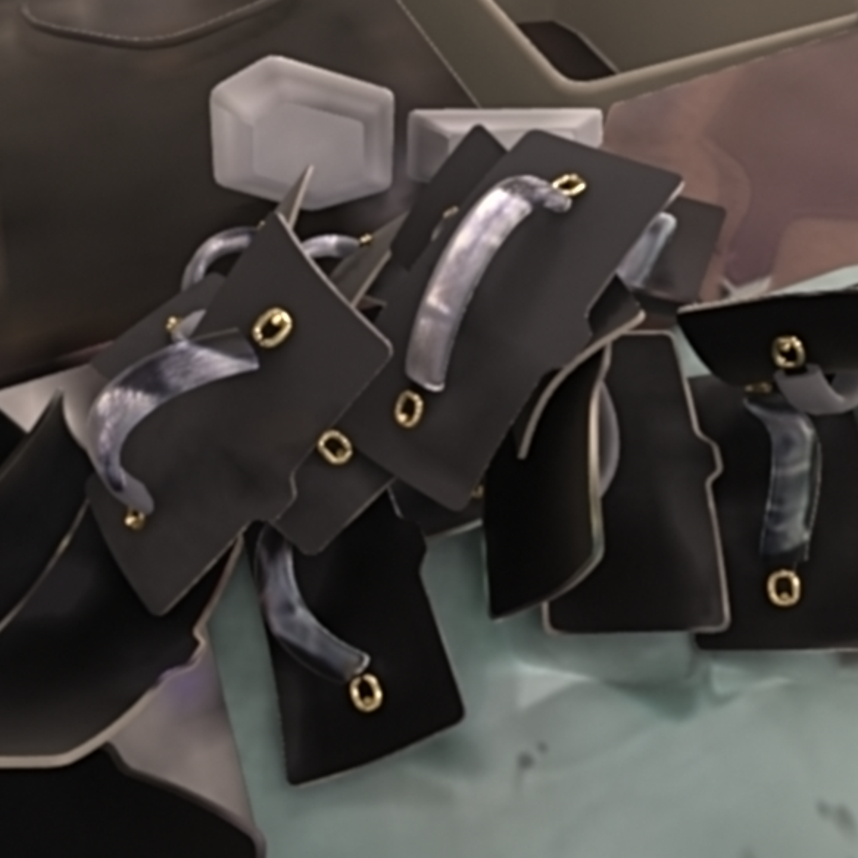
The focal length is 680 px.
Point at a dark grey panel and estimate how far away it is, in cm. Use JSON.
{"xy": [217, 433], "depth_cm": 42.6}
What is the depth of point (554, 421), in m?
0.440
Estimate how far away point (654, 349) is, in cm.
53.8
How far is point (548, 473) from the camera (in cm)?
42.7
